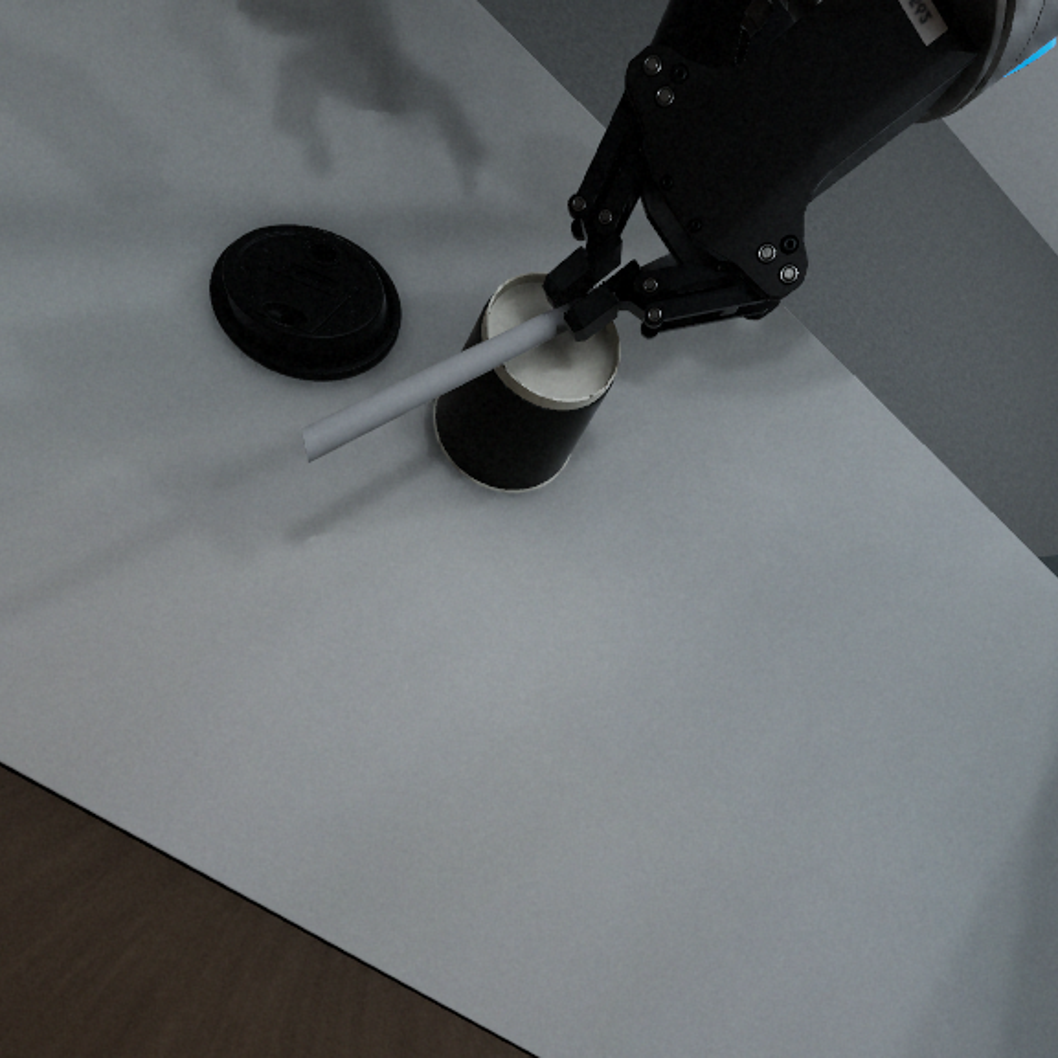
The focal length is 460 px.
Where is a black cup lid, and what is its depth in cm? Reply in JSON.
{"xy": [269, 281], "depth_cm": 22.2}
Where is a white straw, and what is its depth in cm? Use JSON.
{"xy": [406, 399], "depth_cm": 14.5}
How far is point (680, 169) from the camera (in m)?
0.15
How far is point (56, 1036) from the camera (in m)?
0.11
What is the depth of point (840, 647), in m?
0.33
